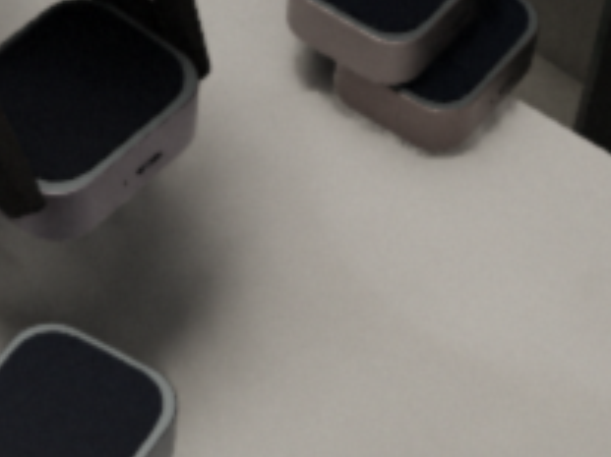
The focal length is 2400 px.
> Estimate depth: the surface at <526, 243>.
0.707 m
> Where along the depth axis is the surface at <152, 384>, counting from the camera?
0.586 m
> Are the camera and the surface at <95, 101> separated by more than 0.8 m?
No
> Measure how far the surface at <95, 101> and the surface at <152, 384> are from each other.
0.070 m
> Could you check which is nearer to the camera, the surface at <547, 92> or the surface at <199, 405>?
The surface at <199, 405>
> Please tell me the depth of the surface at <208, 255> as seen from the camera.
0.696 m
